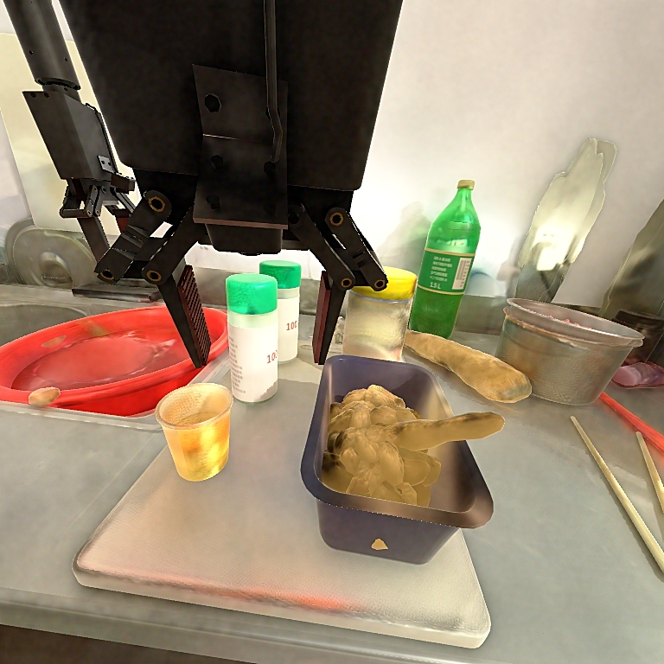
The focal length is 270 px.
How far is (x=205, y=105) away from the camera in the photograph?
0.08 m

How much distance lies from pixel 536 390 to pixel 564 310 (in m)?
0.19

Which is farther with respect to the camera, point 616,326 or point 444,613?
point 616,326

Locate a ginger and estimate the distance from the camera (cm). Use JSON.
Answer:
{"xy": [372, 462], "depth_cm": 20.0}

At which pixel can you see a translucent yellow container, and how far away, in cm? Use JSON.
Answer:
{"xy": [201, 417], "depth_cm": 26.8}

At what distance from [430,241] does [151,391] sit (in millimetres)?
576

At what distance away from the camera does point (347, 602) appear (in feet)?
0.59

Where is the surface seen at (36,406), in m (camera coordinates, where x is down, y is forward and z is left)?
(0.092, 0.334, 0.362)

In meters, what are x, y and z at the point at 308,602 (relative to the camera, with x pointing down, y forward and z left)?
(0.177, 0.178, 0.016)

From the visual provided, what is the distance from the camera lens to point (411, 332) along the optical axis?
57.1 centimetres

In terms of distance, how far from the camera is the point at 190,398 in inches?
10.42

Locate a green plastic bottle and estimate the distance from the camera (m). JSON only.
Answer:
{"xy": [435, 303], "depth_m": 0.587}

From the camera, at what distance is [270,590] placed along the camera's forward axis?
0.18m

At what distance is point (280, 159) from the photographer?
0.09 meters

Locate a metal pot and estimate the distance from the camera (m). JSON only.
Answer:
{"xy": [565, 356], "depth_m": 0.409}

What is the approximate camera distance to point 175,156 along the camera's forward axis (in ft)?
0.32

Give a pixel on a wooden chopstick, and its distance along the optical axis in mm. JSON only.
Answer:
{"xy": [659, 488], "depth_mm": 299}

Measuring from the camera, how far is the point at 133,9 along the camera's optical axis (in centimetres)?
7.2

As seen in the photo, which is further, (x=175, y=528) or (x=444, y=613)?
(x=175, y=528)

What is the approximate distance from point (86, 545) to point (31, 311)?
0.82 m

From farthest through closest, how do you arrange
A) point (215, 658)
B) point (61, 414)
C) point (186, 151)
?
1. point (215, 658)
2. point (61, 414)
3. point (186, 151)

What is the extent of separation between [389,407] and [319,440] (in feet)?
0.24
